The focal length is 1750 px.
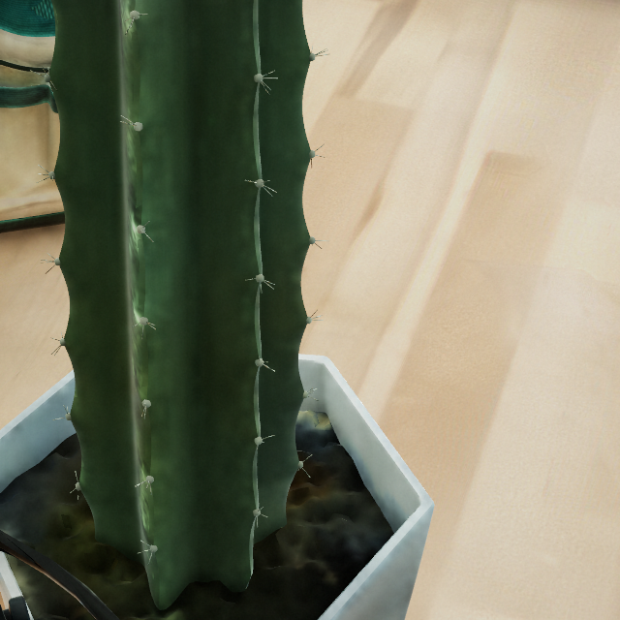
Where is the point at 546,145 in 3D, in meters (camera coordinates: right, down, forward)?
(0.126, -0.088, 0.931)

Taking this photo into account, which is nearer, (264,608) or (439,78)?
(264,608)

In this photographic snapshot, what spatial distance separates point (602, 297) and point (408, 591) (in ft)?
1.045

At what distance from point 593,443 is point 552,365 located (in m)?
0.051

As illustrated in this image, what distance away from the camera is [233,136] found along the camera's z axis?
1.431 feet

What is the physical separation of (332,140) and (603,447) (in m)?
0.256

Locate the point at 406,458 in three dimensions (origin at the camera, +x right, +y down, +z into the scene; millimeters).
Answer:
(41, 64, 748)

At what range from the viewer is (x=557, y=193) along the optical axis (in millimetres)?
898

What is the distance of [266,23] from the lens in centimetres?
43.9

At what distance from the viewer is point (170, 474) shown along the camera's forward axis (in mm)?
499

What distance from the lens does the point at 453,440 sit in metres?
0.758

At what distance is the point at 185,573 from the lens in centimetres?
53.2

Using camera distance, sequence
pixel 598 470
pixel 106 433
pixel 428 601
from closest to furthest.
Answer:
pixel 106 433 → pixel 428 601 → pixel 598 470

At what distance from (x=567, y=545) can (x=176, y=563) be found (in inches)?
9.37

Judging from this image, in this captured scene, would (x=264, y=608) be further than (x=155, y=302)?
Yes

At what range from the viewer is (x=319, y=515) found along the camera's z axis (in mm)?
562

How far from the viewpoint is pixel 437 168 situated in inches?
35.93
